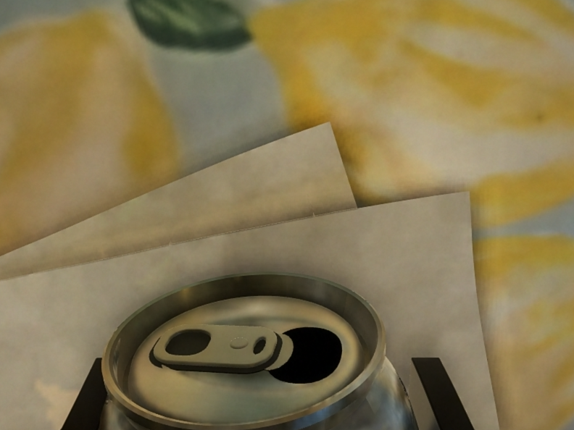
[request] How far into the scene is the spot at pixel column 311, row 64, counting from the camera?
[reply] Its depth is about 6.9in.
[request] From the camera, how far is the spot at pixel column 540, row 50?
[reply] Roughly 6.9in.
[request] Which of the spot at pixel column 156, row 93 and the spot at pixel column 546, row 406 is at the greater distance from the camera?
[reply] The spot at pixel column 546, row 406 is more distant.
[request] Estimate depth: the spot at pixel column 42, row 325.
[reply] The spot at pixel column 42, row 325 sits about 7.5in away.
